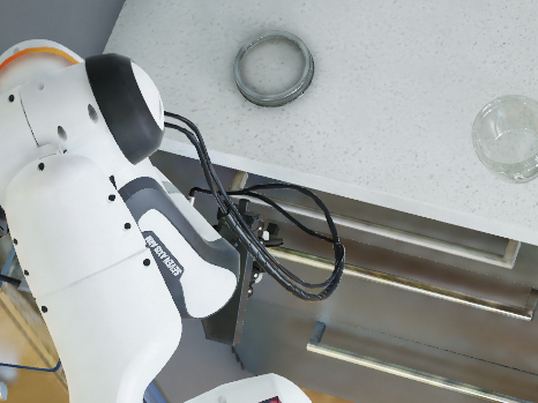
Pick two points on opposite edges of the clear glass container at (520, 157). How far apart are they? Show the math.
Physical size ≈ 9.2 cm
Opposite edges: (512, 94), (512, 183)
Size in the image = 183 - 94 = 89 px
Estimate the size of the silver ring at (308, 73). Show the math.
Physical size ≈ 8.6 cm
Opposite edges: (237, 86), (309, 51)
Size in the image = √((309 - 237)² + (86 - 51)²) = 80 px
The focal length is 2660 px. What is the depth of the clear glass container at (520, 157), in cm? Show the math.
Depth = focal length × physical size / size in the image = 2660 × 9.2 / 89 = 275.0 cm
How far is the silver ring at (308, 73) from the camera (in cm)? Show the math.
Depth = focal length × physical size / size in the image = 2660 × 8.6 / 80 = 285.9 cm
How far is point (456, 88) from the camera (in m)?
2.857
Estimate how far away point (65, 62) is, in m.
2.465
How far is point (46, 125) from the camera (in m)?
2.358
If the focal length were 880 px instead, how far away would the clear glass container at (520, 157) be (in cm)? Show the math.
Depth = focal length × physical size / size in the image = 880 × 9.2 / 89 = 91.0 cm
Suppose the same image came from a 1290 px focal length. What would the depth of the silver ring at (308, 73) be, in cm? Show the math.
Depth = focal length × physical size / size in the image = 1290 × 8.6 / 80 = 138.7 cm
